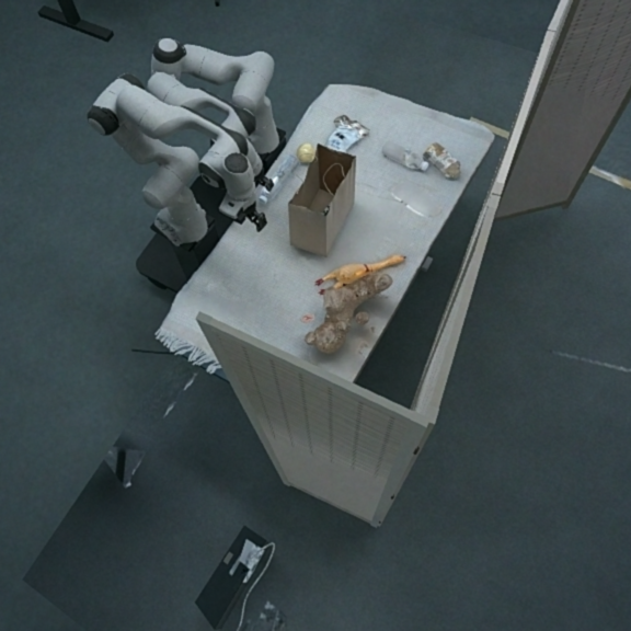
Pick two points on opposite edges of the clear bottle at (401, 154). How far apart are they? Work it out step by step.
True size ≈ 17.3 cm
Edge pixels: (383, 145), (422, 165)
Size in the image = sqrt((422 - 383)^2 + (165 - 145)^2) = 44 px
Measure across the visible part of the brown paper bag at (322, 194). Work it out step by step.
True size ≈ 37.9 cm
Edge pixels: (304, 249), (337, 151)
Size in the image = sqrt((337 - 304)^2 + (249 - 151)^2) = 103 px
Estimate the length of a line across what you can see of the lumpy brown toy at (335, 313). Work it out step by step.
True size ≈ 32.9 cm
Edge pixels: (311, 344), (369, 272)
Size in the image = sqrt((369 - 311)^2 + (344 - 272)^2) = 92 px
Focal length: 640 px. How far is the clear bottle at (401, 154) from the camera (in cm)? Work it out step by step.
Depth = focal length * true size / size in the image = 640 * 17.3 / 44 = 251.6 cm
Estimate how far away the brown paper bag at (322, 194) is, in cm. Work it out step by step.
Depth = focal length * true size / size in the image = 640 * 37.9 / 103 = 235.5 cm
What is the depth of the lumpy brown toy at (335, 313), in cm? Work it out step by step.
Depth = focal length * true size / size in the image = 640 * 32.9 / 92 = 228.9 cm
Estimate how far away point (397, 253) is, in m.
2.40
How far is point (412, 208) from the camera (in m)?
2.47
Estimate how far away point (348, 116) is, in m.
2.70
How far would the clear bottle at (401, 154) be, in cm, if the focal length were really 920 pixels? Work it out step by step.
Depth = focal length * true size / size in the image = 920 * 17.3 / 44 = 361.7 cm
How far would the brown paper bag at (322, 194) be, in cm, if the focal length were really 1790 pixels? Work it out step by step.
Depth = focal length * true size / size in the image = 1790 * 37.9 / 103 = 658.7 cm
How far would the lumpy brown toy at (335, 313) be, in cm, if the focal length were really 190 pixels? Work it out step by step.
Depth = focal length * true size / size in the image = 190 * 32.9 / 92 = 67.9 cm
